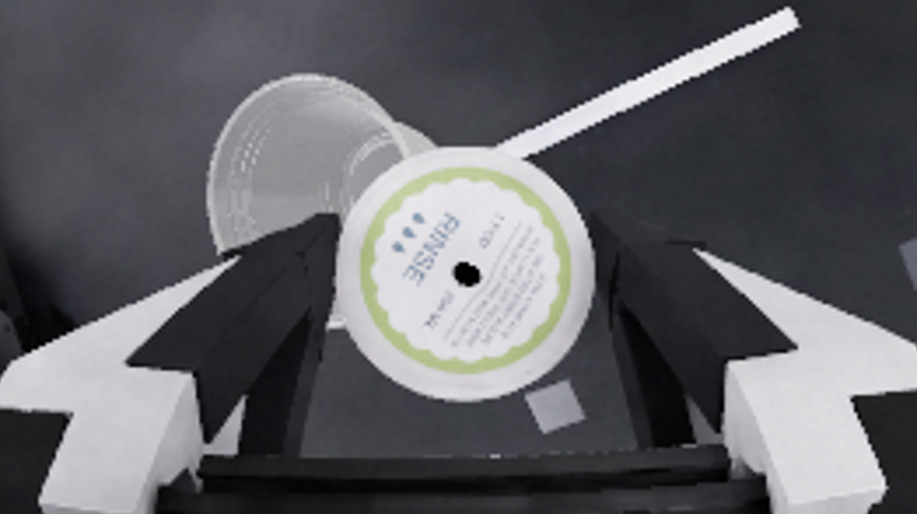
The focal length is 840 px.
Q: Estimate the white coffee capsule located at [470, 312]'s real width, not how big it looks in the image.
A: My estimate is 5.0 centimetres.
